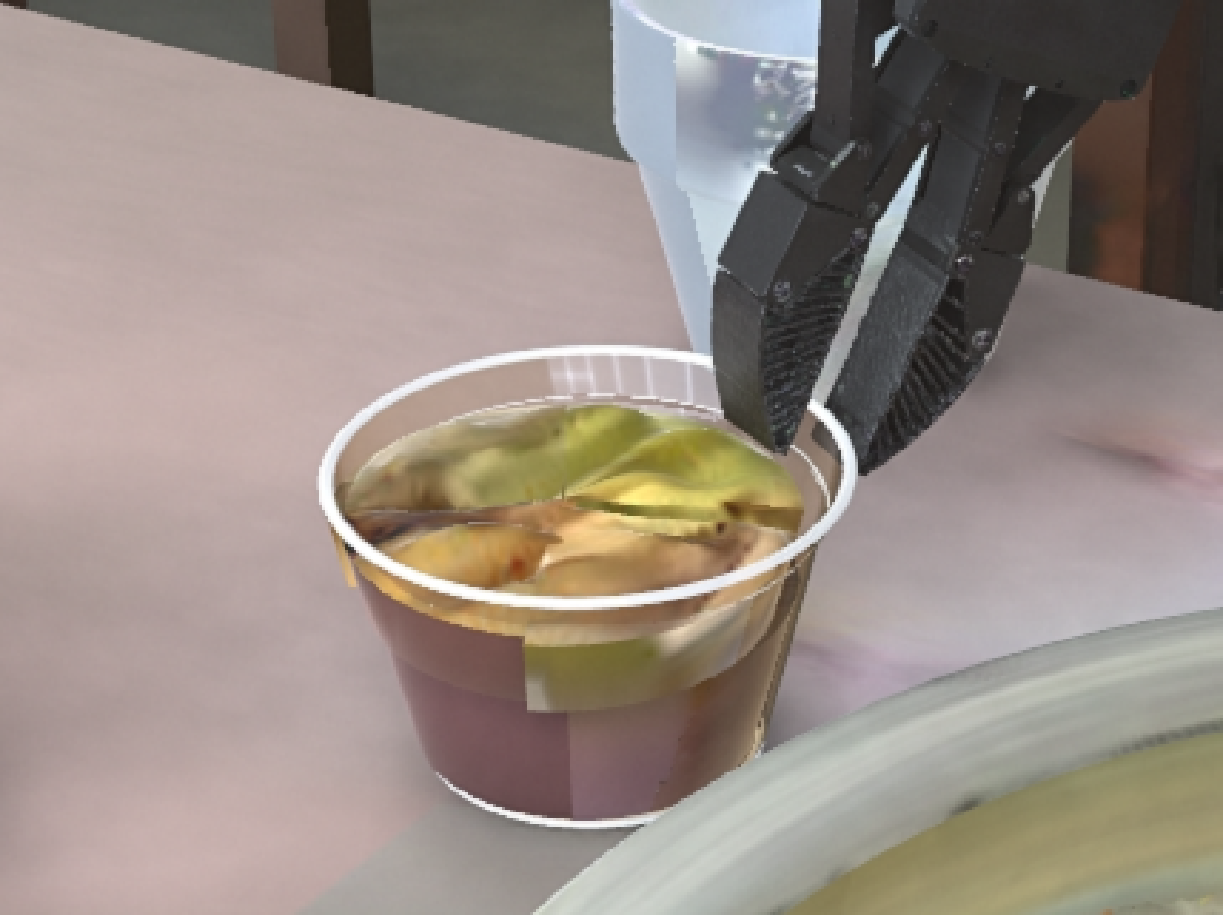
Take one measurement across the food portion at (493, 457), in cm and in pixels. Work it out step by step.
Real size ≈ 5.9 cm
Edge pixels: (359, 472), (567, 450)
Size in the image = √((567 − 359)² + (472 − 450)²) = 209 px
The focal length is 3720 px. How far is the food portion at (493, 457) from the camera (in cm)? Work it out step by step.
Depth = focal length × real size / size in the image = 3720 × 5.9 / 209 = 105.0 cm
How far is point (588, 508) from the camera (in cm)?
101.2
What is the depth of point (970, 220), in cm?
101.1
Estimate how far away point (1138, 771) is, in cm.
75.4
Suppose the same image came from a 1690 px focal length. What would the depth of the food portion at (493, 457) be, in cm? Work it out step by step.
Depth = focal length × real size / size in the image = 1690 × 5.9 / 209 = 47.7 cm
